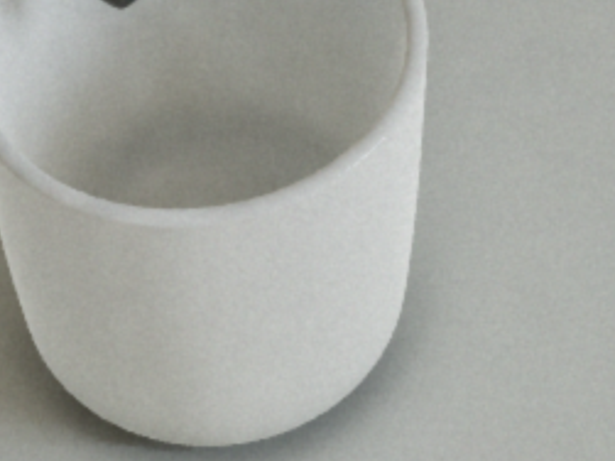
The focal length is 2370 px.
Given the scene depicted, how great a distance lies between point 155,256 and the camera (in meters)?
0.42

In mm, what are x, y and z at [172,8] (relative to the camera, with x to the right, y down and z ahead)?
(-27, -45, 484)

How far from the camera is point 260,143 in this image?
1.685 feet

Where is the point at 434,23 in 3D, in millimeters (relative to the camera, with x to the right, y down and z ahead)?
(29, -47, 544)

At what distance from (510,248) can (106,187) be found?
3.44 inches

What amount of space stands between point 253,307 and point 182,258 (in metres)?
0.02

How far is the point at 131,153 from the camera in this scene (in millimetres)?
511

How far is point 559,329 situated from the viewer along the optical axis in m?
0.50

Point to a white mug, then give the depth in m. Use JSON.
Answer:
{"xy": [113, 143], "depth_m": 0.508}

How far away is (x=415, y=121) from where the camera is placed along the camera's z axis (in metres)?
0.43

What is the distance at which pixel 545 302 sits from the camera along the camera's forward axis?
1.646 ft

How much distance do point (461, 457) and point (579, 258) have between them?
0.05 m

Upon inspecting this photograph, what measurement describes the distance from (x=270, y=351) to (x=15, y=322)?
7.7 cm

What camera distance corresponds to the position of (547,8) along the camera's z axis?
546 millimetres

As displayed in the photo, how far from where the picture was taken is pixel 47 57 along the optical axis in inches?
18.55
